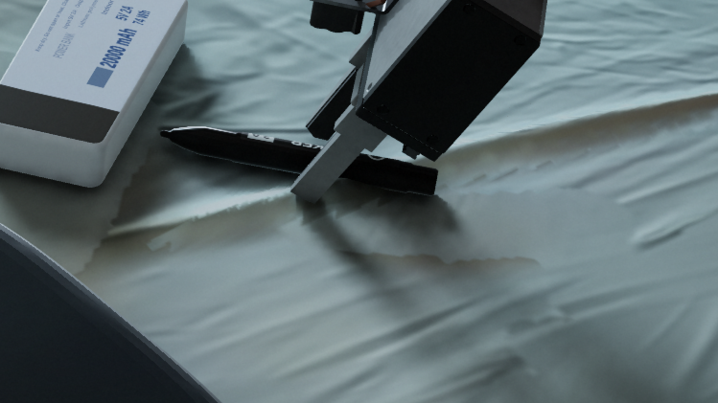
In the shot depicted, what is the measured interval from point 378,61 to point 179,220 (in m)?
0.133

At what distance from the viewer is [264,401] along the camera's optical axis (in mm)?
1247

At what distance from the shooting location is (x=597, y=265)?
1349 mm

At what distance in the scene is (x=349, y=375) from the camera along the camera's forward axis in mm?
1267

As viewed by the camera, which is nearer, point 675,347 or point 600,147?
point 675,347

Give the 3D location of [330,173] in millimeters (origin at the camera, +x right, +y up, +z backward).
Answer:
(-14, 13, -1339)

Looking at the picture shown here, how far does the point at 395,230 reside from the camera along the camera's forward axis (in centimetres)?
135.1

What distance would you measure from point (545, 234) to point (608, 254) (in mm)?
31

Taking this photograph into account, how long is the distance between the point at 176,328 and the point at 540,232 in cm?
19.5

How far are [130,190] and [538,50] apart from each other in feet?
0.829

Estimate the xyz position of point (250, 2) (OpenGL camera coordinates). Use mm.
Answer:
(-57, 104, -1481)

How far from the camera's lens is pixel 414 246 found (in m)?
1.343

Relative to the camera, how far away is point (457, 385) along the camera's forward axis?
1.271m

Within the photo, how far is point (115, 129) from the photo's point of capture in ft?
4.405

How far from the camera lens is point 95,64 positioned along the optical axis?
4.512 feet

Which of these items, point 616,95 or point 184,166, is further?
point 616,95

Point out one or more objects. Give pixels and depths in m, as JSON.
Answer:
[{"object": "black marker pen", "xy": [258, 153], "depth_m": 1.364}]
